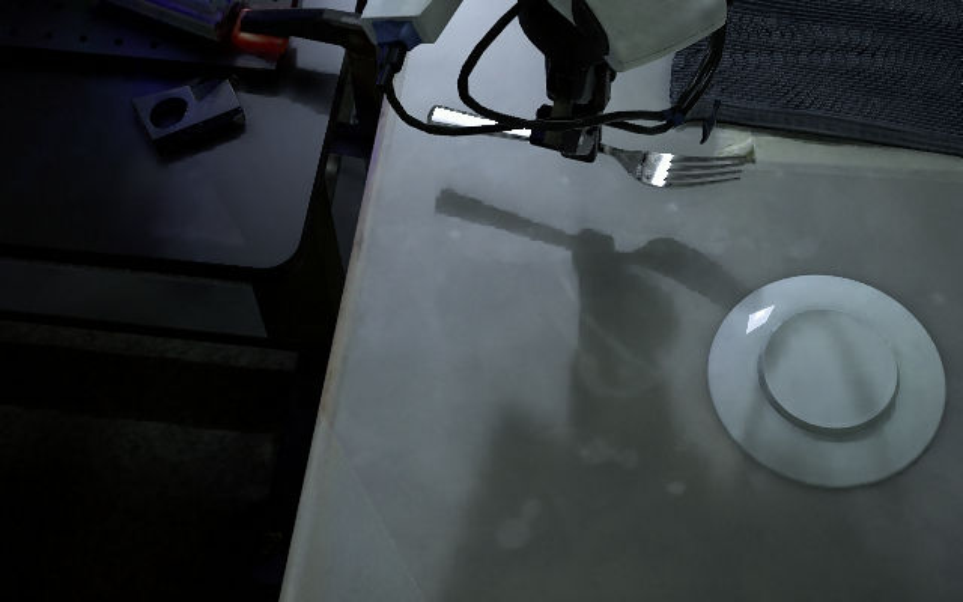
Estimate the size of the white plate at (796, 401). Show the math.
Physical size ≈ 13.8 cm
Edges: (709, 381), (944, 381)
Size in pixels = 944 - 709 = 235 px
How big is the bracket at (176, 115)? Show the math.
Physical size ≈ 6.4 cm
Edges: (144, 128), (235, 94)
Size in pixels = √((235 - 144)² + (128 - 94)²) = 97 px
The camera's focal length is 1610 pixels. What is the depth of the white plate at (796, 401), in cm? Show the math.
Depth = focal length · physical size / size in pixels = 1610 · 13.8 / 235 = 94.5 cm
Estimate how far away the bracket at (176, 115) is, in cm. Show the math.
Depth = focal length · physical size / size in pixels = 1610 · 6.4 / 97 = 106.2 cm
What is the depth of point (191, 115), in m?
1.073
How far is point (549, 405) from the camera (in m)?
0.947
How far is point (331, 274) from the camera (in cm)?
161.9
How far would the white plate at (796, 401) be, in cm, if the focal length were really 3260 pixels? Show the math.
Depth = focal length · physical size / size in pixels = 3260 · 13.8 / 235 = 191.4 cm
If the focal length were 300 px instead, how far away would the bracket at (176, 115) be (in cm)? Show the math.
Depth = focal length · physical size / size in pixels = 300 · 6.4 / 97 = 19.8 cm
